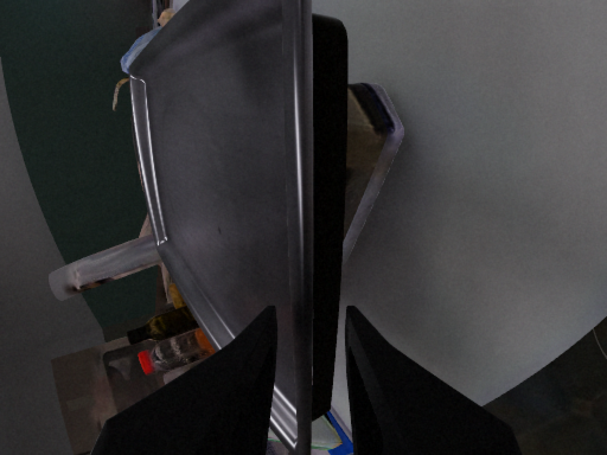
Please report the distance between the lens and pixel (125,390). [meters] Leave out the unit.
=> 0.48
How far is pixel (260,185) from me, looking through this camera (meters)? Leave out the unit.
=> 0.13
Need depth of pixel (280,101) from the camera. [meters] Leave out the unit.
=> 0.10
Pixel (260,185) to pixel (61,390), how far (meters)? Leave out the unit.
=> 0.65
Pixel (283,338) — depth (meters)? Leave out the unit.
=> 0.16
